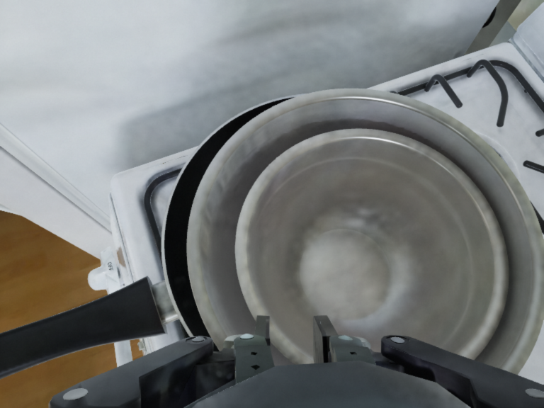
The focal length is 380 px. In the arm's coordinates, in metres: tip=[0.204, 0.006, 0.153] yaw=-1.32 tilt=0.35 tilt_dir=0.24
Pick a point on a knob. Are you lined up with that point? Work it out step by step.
Knob: pixel (110, 280)
Where the gripper would land: (286, 338)
Offset right in the image: about -0.178 m
Offset up in the image: about 0.064 m
Image right, in the arm's axes = (cos(yaw), sin(yaw)) = (cos(-1.32), sin(-1.32)) = (0.248, -0.969)
Image up, in the arm's axes = (-sin(yaw), cos(yaw)) = (0.969, 0.248)
Move = offset right * image right + offset up * image up = -0.178 * (0.248, -0.969) + 0.064 * (0.969, 0.248) = (0.018, 0.188) m
Target = tip + move = (0.204, 0.006) + (0.018, 0.188) = (0.222, 0.194) m
Length of the move = sqrt(0.018^2 + 0.188^2) = 0.189 m
Lined up (within 0.02 m)? 0.189 >= 0.02, so no
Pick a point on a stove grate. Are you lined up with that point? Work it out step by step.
Stove grate: pixel (514, 71)
Where the gripper would land: (286, 338)
Offset right in the image: about 0.281 m
Offset up in the image: about 0.305 m
Image right, in the arm's axes = (cos(yaw), sin(yaw)) = (cos(-1.32), sin(-1.32)) = (0.248, -0.969)
Image up, in the arm's axes = (-sin(yaw), cos(yaw)) = (0.969, 0.248)
Move = offset right * image right + offset up * image up = 0.281 * (0.248, -0.969) + 0.305 * (0.969, 0.248) = (0.365, -0.197) m
Target = tip + move = (0.204, 0.006) + (0.365, -0.197) = (0.569, -0.191) m
Length of the move = sqrt(0.365^2 + (-0.197)^2) = 0.415 m
Lined up (within 0.02 m)? 0.415 >= 0.02, so no
